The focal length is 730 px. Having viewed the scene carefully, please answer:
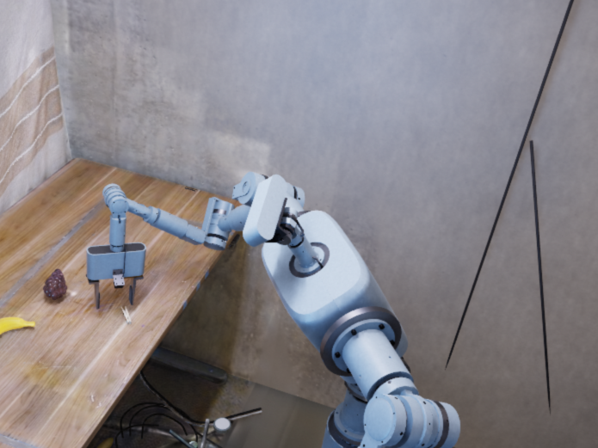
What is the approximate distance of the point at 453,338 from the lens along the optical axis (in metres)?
2.712

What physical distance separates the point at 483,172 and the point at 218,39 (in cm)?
97.6

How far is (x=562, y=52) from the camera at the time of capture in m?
2.123

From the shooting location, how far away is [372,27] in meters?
2.253

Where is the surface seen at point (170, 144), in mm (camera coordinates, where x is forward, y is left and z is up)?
(2677, 472, 295)

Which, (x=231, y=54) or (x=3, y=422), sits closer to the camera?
(x=3, y=422)

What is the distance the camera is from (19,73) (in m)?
2.379

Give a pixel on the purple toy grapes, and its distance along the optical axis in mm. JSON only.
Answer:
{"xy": [56, 291], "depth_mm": 2065}

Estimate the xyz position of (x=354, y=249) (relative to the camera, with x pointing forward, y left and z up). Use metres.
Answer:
(1.463, -0.112, -0.052)

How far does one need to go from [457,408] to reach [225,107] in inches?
57.81

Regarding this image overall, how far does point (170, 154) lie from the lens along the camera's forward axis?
8.855 feet

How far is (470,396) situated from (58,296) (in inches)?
63.18

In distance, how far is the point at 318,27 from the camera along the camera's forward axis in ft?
7.554

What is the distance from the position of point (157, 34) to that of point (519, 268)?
1476 millimetres

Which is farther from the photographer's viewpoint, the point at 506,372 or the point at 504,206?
the point at 506,372

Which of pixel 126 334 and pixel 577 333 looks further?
pixel 577 333

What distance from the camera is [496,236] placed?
2.463m

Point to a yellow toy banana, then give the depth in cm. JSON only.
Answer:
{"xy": [10, 324], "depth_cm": 196.7}

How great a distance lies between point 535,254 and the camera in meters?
2.452
